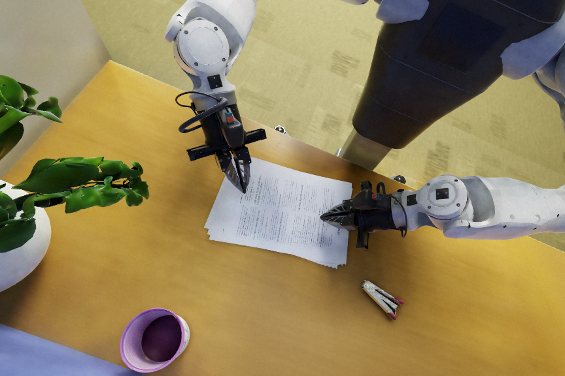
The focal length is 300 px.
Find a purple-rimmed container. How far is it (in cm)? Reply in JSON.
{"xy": [155, 348], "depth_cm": 53.3}
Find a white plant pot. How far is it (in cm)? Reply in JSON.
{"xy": [16, 245], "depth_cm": 27.1}
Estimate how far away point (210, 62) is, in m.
0.474
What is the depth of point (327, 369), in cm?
58.3
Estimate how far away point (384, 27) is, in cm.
48.9
